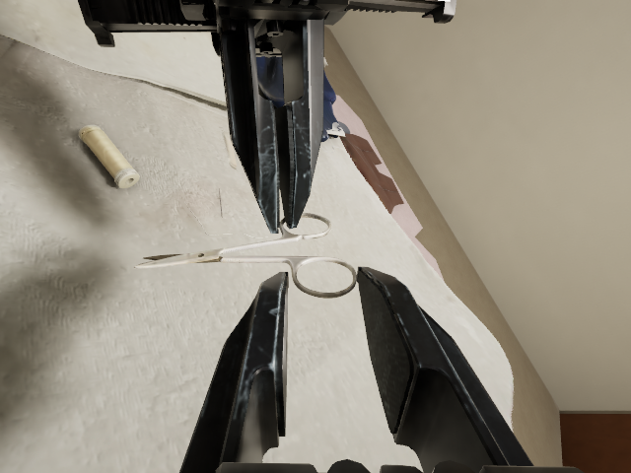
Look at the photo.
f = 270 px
What's the 3D distance the point at (389, 412) to the pale yellow thread spool at (106, 157)? [centimetres]

25 cm.

which one is more distant the small silver scissors at (184, 259) or the point at (196, 153)

The point at (196, 153).

How far into the scene is the point at (389, 412), counting from the camera? [centimetres]

7 cm.

